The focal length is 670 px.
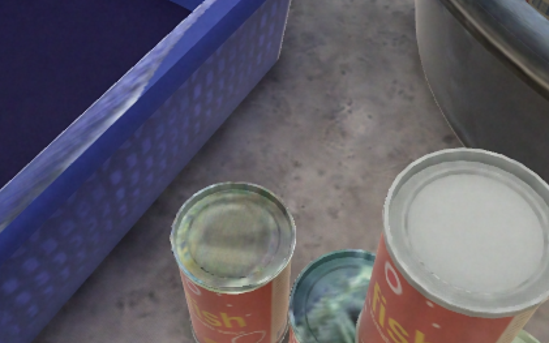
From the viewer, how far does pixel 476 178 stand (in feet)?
0.62

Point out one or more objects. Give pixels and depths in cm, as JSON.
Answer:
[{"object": "small can", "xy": [244, 273], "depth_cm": 26.7}]

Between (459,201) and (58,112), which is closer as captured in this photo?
(459,201)

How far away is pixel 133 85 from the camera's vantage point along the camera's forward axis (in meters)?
0.28

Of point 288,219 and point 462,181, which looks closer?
point 462,181

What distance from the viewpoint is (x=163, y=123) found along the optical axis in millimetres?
334

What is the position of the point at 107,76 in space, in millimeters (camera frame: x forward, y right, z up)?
(436, -108, 62)

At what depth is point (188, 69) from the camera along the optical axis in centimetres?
29.1

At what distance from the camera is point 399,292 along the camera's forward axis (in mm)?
180

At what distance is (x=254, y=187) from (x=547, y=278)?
0.467 ft

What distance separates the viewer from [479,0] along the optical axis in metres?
0.26

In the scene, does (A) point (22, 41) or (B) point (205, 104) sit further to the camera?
(A) point (22, 41)

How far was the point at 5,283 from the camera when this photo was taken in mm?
284

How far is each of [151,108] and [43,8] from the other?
0.24m

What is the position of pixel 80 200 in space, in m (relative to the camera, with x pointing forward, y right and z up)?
(0.302, -0.086, -0.013)

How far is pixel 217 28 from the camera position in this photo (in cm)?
29.9

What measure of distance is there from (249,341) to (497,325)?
159mm

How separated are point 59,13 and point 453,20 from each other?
0.28 metres
